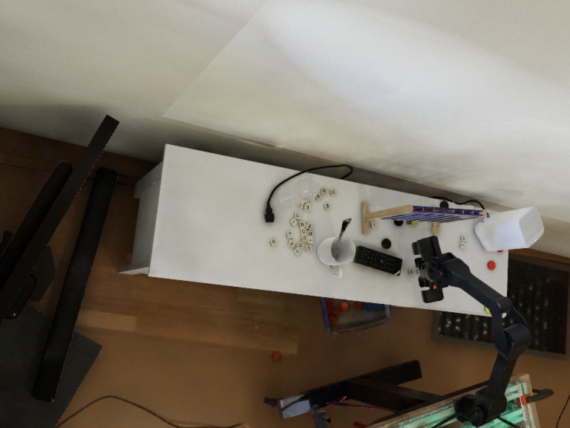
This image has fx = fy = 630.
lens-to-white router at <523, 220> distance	2.0 m
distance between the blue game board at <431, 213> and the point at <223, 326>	1.0 m
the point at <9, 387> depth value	2.1 m
